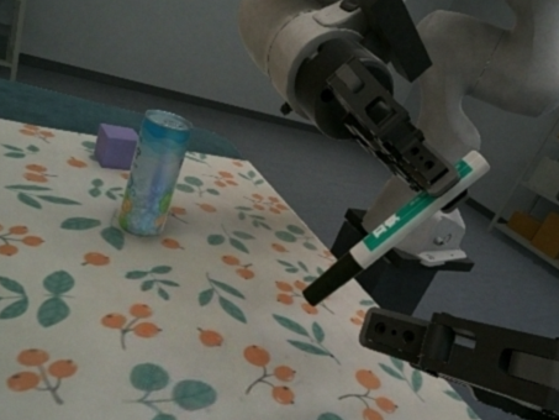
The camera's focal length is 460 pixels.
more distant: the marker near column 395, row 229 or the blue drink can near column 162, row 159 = The blue drink can
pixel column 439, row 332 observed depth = 19 centimeters
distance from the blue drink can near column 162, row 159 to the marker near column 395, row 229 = 32 centimeters
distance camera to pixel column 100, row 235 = 54 centimeters
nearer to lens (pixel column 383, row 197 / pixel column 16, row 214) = Pixel column 16, row 214
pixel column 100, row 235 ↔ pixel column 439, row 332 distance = 44 centimeters
